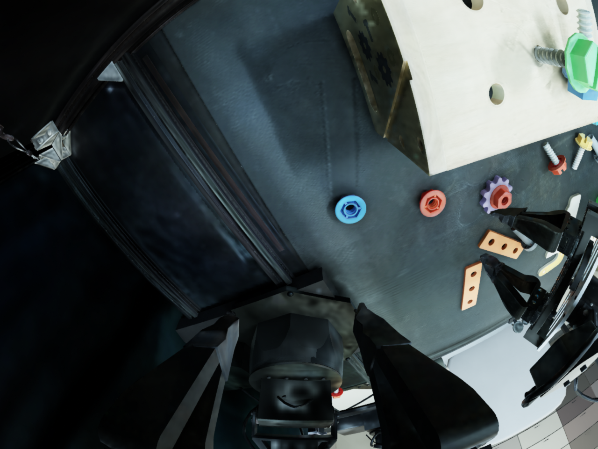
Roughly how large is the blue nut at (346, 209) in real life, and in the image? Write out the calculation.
Actual size ≈ 3.4 cm
Edges: (335, 209), (366, 209)
Size in the image = 366 - 335 = 31 px
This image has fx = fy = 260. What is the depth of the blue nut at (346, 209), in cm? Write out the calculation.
Distance from the camera = focal length × actual size / size in the image = 260 × 3.4 / 31 = 28.5 cm
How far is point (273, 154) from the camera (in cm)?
25.9
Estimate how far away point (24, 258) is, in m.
0.161
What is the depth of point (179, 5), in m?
0.162
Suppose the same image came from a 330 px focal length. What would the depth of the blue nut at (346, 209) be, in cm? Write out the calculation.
Distance from the camera = focal length × actual size / size in the image = 330 × 3.4 / 31 = 36.2 cm
